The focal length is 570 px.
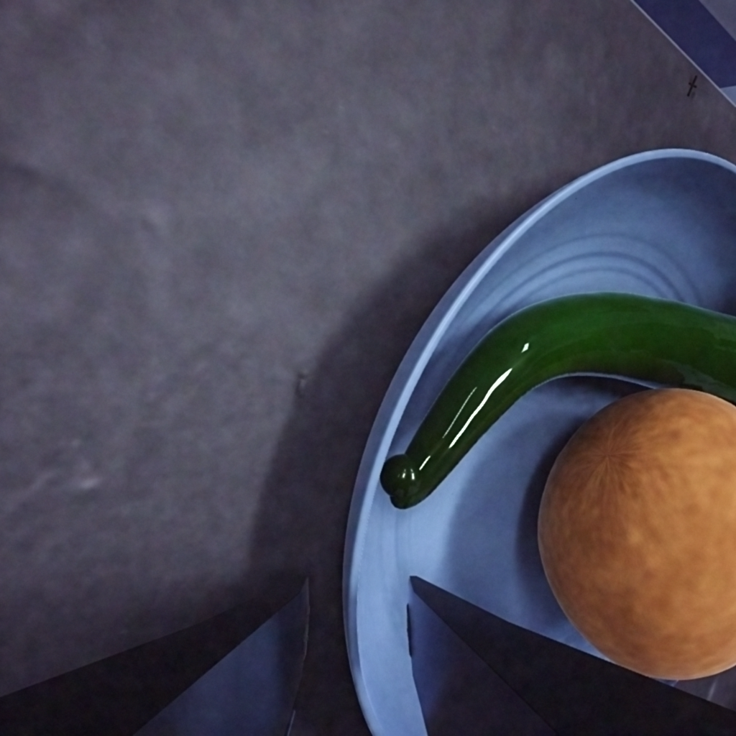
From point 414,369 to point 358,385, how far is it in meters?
0.031

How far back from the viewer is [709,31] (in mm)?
457

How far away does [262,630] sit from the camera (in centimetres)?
8.8

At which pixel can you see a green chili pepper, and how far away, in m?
(604,318), 0.144 m

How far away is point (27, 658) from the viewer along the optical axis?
116 mm

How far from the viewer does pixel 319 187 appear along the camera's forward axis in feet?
0.408

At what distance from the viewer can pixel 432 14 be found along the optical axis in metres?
0.129

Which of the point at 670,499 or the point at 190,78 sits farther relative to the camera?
the point at 670,499

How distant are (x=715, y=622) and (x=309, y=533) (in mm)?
100

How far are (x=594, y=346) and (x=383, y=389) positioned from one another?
0.177ft

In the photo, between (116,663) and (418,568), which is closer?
(116,663)

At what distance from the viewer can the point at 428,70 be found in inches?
5.18

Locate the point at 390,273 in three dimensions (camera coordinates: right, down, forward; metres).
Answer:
(0.006, -0.023, 0.139)

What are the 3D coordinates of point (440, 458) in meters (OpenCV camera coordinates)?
(0.015, 0.019, 0.120)

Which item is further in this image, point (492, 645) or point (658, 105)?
point (658, 105)

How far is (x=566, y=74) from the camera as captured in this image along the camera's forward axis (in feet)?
0.504

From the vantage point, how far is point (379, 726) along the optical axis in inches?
5.24

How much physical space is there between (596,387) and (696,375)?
0.029m
